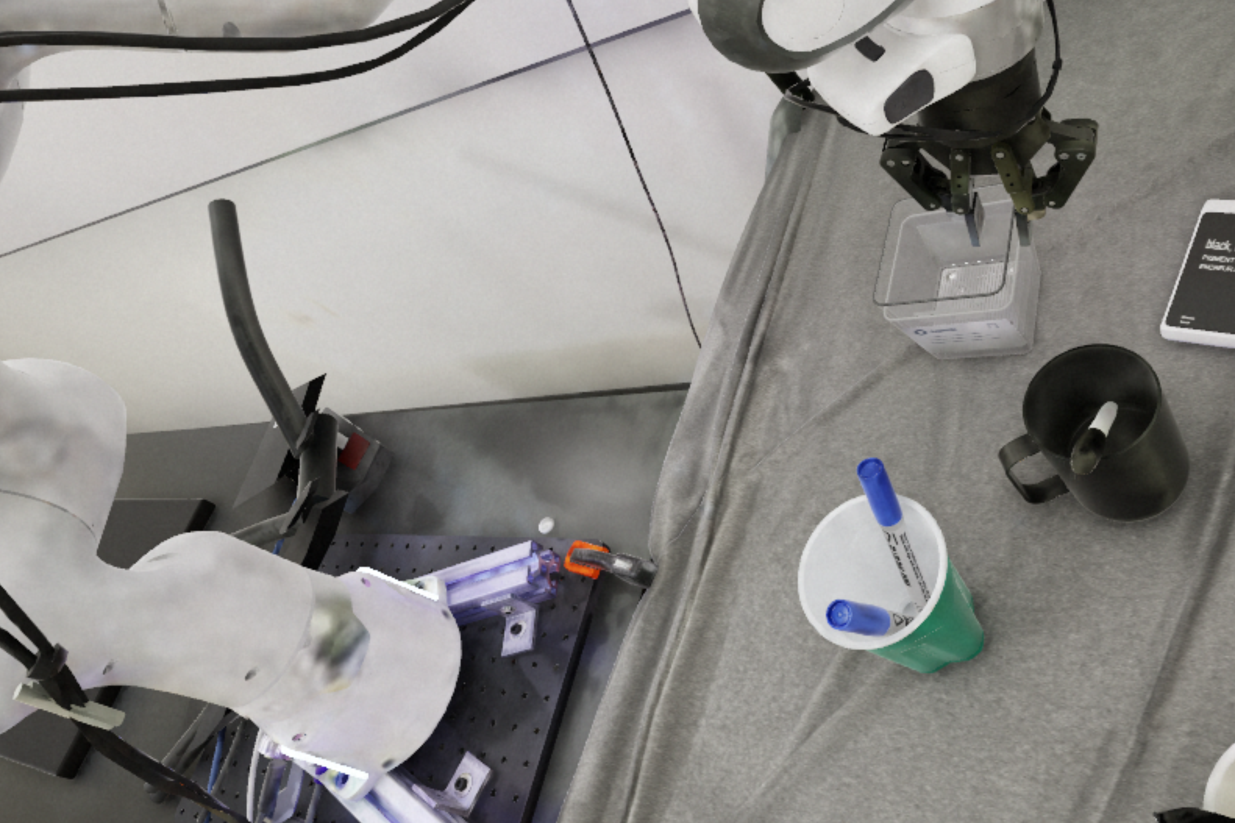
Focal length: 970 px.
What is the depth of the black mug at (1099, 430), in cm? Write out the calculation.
True size: about 10.4 cm
Edge pixels: (1023, 414), (1186, 448)
Size in the image = sqrt((1186 - 1023)^2 + (448 - 414)^2) = 167 px
Depth = focal length * true size / size in the image = 970 * 10.4 / 167 = 60.4 cm
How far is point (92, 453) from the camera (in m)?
0.62
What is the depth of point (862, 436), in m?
0.79
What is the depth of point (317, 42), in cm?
37.8
